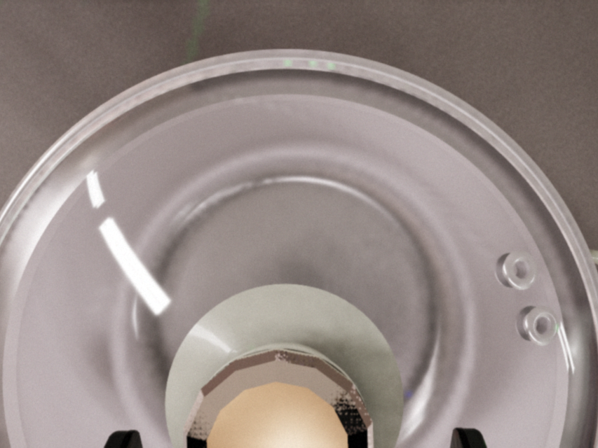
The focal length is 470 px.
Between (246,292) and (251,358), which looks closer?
(251,358)

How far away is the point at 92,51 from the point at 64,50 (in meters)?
0.019

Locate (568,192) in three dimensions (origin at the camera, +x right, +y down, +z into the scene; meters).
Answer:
(0.181, -0.021, 0.306)

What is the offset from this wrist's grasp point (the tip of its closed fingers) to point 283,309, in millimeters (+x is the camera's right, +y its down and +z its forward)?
(-4, -28, 14)

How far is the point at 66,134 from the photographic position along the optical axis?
0.172 meters

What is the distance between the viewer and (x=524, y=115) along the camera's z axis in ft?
1.009

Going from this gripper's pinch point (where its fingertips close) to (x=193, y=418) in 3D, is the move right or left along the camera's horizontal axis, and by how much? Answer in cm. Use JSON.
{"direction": "left", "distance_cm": 2.5}

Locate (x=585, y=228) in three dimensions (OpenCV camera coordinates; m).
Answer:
(0.192, 0.003, 0.306)

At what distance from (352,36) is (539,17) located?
0.414 feet

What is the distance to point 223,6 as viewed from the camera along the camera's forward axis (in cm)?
31.3

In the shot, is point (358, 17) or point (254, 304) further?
point (358, 17)

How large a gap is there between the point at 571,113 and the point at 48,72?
34.8 centimetres

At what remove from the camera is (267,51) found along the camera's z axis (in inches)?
6.70

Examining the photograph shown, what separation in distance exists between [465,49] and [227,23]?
0.523 ft

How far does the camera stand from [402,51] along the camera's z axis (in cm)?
31.0

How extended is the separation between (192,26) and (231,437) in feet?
0.904

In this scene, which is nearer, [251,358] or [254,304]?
[251,358]

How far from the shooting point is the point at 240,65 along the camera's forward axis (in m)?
0.166

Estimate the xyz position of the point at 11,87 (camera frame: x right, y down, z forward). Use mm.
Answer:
(-188, -90, 315)

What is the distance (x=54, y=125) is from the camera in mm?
314

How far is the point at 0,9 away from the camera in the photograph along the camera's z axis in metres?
0.316

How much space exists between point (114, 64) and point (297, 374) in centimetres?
27.4

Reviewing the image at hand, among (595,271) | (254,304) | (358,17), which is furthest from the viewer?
(358,17)

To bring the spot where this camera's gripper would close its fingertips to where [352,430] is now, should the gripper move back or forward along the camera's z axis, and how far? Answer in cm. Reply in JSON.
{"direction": "back", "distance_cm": 1.8}

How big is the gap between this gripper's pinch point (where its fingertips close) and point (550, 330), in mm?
89

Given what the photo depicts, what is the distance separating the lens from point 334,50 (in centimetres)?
31.1

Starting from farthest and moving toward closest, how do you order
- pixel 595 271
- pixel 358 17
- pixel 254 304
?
pixel 358 17
pixel 595 271
pixel 254 304
